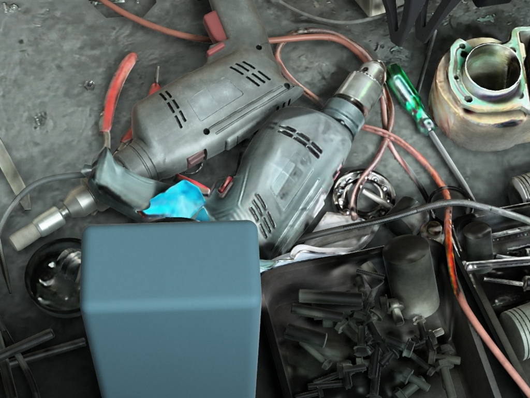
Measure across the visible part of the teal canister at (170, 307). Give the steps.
Physical size ≈ 12.5 cm
Endpoints: (80, 307), (261, 307)
Size in the image = 261 − 80 = 181 px
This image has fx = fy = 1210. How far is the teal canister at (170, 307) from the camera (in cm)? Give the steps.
Distance from the camera = focal length × physical size / size in the image = 1210 × 12.5 / 181 = 83.6 cm
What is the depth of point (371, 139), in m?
1.202
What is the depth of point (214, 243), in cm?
85.8
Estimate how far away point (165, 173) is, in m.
1.141
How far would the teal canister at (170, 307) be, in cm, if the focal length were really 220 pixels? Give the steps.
Distance from the camera = focal length × physical size / size in the image = 220 × 12.5 / 181 = 15.2 cm
